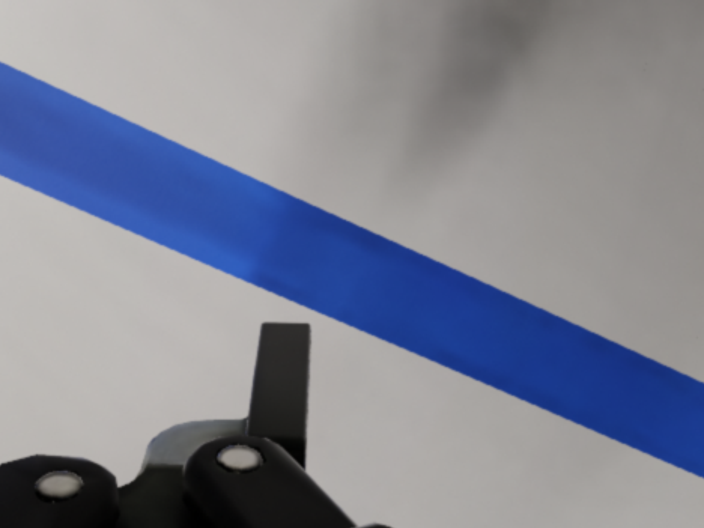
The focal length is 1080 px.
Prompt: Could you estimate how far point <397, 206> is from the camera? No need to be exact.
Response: roughly 9 in

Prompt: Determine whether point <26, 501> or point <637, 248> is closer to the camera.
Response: point <26, 501>

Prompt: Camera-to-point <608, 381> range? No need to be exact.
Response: roughly 10 in

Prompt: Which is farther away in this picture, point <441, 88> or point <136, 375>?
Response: point <136, 375>

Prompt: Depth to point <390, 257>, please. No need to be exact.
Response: roughly 9 in

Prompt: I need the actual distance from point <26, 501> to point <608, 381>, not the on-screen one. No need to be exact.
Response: roughly 7 in

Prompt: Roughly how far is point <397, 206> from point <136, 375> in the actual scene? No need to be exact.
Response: roughly 3 in

